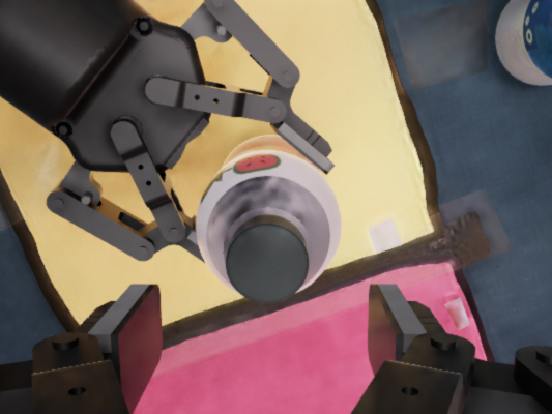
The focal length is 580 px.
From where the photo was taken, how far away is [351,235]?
16.27 inches

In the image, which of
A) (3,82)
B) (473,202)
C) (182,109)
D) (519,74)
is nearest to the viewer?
(3,82)

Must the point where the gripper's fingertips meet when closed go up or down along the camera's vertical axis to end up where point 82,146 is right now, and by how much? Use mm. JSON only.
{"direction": "up", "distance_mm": 60}

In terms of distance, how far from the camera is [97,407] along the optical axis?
0.265ft

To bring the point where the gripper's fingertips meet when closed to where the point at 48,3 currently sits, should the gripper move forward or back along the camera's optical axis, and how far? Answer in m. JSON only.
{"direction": "forward", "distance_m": 0.083}

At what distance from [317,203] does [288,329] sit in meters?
0.213

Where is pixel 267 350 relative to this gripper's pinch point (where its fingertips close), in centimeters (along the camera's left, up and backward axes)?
(0.3, -7.6, -27.6)

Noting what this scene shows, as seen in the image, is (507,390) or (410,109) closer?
(507,390)

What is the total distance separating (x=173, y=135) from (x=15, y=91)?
0.238 ft

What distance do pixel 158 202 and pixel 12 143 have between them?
17.5 cm

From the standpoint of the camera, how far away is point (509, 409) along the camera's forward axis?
0.341ft

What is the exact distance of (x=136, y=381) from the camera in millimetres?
134

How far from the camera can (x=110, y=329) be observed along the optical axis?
0.404ft

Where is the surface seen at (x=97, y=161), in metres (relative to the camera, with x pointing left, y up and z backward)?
(0.087, 0.022, -0.285)

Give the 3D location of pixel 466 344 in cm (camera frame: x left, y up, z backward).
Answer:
(-3.7, -2.7, -11.2)

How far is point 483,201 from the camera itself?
40.9 centimetres

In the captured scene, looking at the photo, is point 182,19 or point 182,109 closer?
point 182,109

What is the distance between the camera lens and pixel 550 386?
0.095 m

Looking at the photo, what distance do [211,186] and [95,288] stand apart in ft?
0.704

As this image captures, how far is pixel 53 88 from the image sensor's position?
0.815 ft

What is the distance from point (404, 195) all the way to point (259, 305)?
0.436ft

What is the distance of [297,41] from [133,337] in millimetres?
297

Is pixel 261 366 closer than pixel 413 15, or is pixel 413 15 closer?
pixel 413 15

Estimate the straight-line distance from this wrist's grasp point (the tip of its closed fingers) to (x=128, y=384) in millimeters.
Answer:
41

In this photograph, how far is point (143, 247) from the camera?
0.299 m

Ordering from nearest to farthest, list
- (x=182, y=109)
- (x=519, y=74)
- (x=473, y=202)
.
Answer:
(x=182, y=109)
(x=519, y=74)
(x=473, y=202)

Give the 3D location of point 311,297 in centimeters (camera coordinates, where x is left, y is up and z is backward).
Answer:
(-2.6, -6.6, -42.3)
